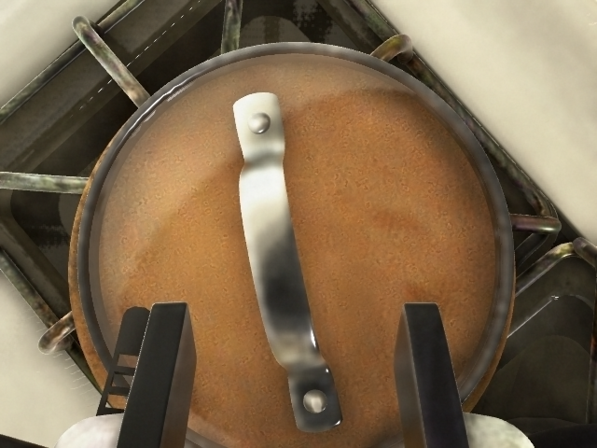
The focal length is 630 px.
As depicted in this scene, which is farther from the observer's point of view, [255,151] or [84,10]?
[84,10]

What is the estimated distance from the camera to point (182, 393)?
125 millimetres

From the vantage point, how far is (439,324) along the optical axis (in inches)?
4.92

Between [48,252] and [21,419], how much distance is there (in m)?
0.083

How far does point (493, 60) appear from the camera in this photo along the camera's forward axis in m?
0.293

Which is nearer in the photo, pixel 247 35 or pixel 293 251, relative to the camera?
pixel 293 251

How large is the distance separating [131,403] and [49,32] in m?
0.254

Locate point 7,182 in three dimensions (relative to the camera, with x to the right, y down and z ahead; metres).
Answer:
(-0.126, -0.018, 0.273)

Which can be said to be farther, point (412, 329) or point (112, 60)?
point (112, 60)

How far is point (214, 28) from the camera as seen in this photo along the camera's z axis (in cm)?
32.0

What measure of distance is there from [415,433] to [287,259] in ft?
0.293

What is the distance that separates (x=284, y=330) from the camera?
200 millimetres

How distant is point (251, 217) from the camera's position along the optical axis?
0.657 feet

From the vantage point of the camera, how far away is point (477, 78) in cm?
29.4

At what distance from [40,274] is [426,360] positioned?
244 millimetres

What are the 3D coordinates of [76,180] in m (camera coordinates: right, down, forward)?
(-0.095, -0.019, 0.270)

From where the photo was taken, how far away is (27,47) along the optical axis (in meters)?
0.312
